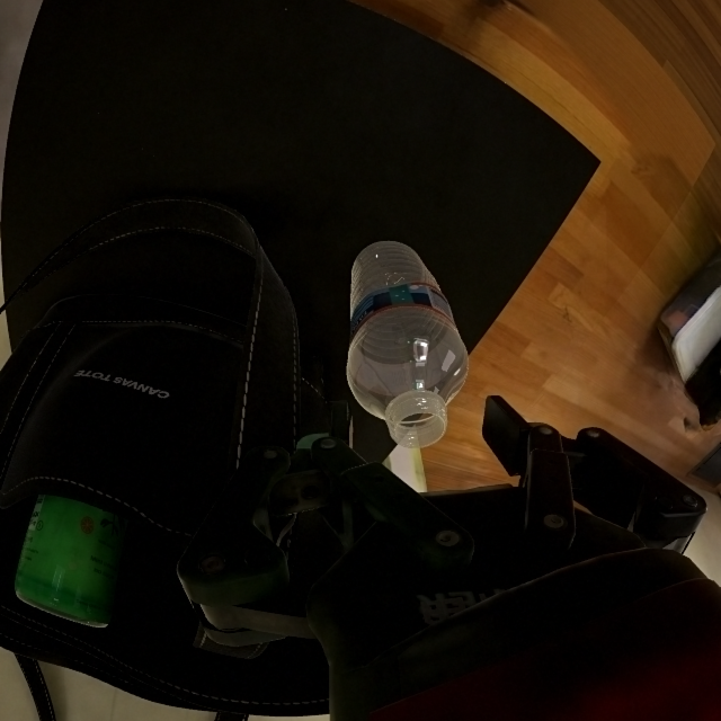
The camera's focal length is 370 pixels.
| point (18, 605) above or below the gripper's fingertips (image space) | Below. |
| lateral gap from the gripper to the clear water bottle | Left by 0.6 centimeters. |
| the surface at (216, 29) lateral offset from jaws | Left by 13.2 centimeters. |
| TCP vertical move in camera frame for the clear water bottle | Up. |
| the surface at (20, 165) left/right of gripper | Left. |
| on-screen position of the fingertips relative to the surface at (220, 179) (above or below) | Below. |
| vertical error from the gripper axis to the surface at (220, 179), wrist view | Up by 14.1 centimeters. |
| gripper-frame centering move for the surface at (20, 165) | Left by 36.4 centimeters, up by 19.9 centimeters. |
